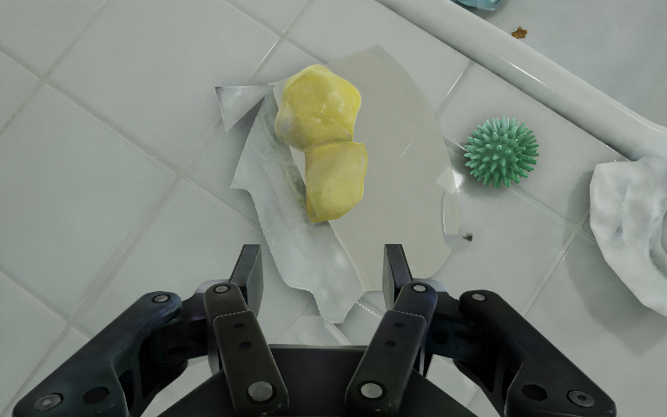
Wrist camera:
shallower of the spot at column 119, row 228 and the spot at column 355, row 360: spot at column 355, row 360
the green spiky ball seen at column 491, row 149 distance to camera (centimetres): 28
the spot at column 533, row 337 distance to camera (centimetres): 14
d(the spot at column 297, row 60, the green spiky ball seen at column 491, row 149) (centimetres): 14
the spot at column 325, row 298 depth (from camera) (centimetres): 29
distance camera to the spot at column 628, row 314 (centimetres): 30
depth to the spot at column 126, row 208 (centimetres): 31
